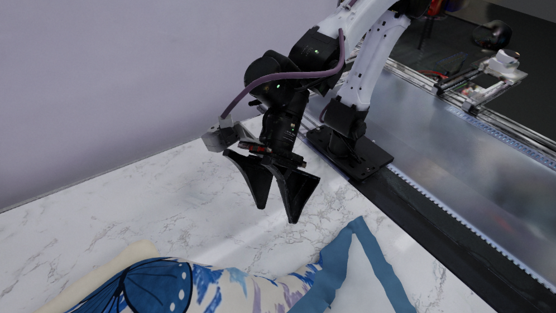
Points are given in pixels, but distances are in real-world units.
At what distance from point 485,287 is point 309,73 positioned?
0.510 meters

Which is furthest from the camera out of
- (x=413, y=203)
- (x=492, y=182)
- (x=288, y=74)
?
(x=492, y=182)

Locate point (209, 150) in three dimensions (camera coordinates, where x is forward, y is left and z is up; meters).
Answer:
(0.463, 0.101, 0.009)

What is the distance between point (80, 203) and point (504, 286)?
32.91 inches

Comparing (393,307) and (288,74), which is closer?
(288,74)

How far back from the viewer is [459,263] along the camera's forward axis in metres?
0.600

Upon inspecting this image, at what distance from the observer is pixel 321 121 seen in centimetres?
76.1

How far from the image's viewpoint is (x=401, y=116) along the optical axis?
0.937 metres

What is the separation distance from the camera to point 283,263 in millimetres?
584

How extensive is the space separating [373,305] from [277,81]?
0.394 metres

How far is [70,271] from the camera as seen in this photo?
1.816 ft

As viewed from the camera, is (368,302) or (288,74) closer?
(288,74)

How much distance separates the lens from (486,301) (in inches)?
21.63

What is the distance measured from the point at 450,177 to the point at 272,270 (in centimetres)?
49.5

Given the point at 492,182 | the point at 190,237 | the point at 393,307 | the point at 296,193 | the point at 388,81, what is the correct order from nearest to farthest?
1. the point at 296,193
2. the point at 393,307
3. the point at 190,237
4. the point at 492,182
5. the point at 388,81

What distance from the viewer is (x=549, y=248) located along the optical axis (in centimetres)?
63.2

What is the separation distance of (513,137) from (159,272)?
96.8cm

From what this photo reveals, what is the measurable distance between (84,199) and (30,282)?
0.590 ft

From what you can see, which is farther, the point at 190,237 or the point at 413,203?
the point at 413,203

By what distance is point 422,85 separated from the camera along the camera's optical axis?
108.0 cm

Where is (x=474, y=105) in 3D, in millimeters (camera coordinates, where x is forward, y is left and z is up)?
(956, -594, 155)

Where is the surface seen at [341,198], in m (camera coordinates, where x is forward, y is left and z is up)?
(0.703, -0.141, -0.093)

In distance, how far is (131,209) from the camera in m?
0.655
